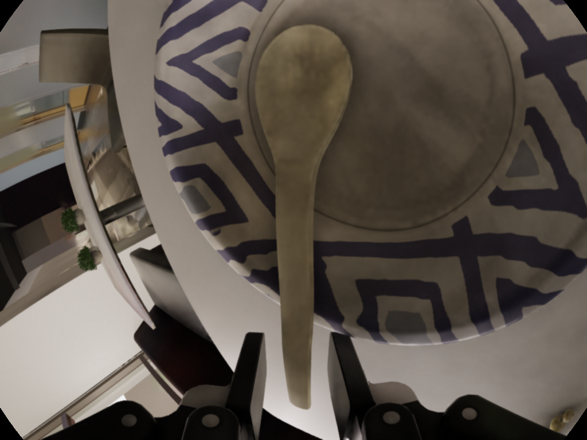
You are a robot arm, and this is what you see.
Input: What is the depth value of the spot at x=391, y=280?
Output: ~0.067 meters
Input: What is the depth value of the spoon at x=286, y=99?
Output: ~0.079 meters
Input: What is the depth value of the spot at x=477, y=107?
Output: ~0.051 meters
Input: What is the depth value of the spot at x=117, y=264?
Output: ~0.548 meters
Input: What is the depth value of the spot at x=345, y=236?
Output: ~0.086 meters
